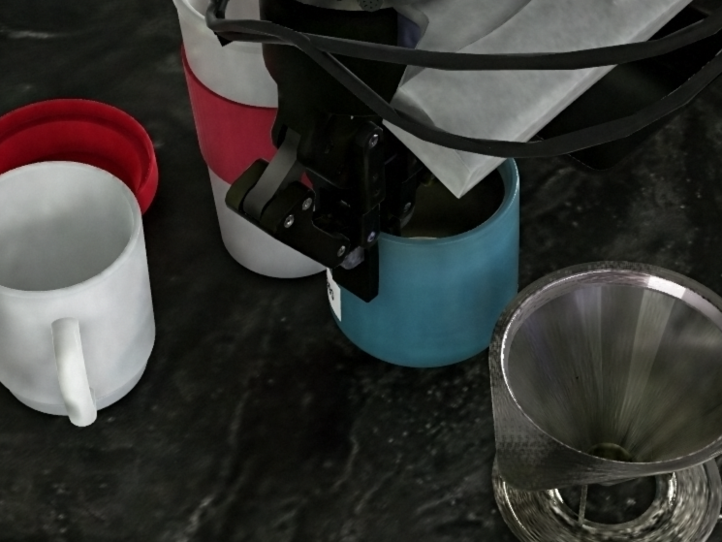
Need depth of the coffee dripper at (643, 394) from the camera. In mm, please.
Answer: 730
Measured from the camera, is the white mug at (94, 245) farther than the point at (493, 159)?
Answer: Yes
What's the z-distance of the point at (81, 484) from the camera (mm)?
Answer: 747
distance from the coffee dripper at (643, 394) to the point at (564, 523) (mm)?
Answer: 64
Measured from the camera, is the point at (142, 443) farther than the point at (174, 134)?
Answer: No
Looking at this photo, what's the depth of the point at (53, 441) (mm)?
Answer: 762
